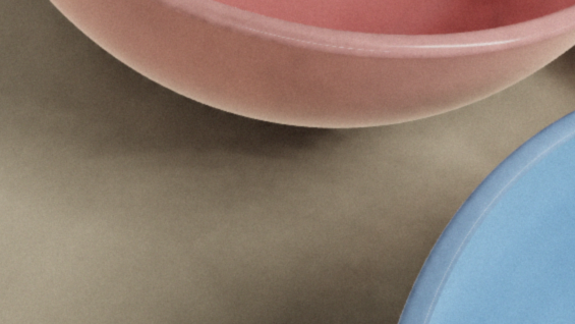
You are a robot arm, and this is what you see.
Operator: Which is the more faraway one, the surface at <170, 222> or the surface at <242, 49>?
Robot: surface at <170, 222>
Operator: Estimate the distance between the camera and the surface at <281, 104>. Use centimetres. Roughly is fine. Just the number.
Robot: 14
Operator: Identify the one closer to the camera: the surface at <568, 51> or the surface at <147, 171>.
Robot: surface at <147, 171>
